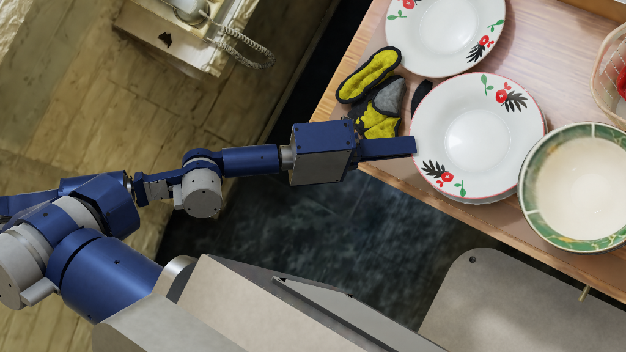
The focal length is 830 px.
The spot at pixel (329, 234) or the telephone cord near (228, 49), which one's closer? Reply in plain English.
The telephone cord near (228, 49) is closer.

How far away from the viewer does the spot at pixel (369, 211) sit (m)? Reply in plain English.
Looks like 2.07 m.

Work out how far the spot at pixel (533, 335) is from the camera's viewpoint. Answer in m. Reply in plain English.
The depth is 1.48 m.

Is the spot at pixel (29, 258) less than 0.43 m from the camera?
no

Measure how far the spot at pixel (401, 274) and the telephone cord near (228, 49) are from each other. Answer in m. Reply in plain English.
Best guess: 0.75 m.

How far from the camera would you say the spot at pixel (401, 274) is (m)? Reply in plain English.
Approximately 2.00 m.

How far from the camera would you say the spot at pixel (486, 229) is (m)? Reply in plain English.
The depth is 1.23 m.

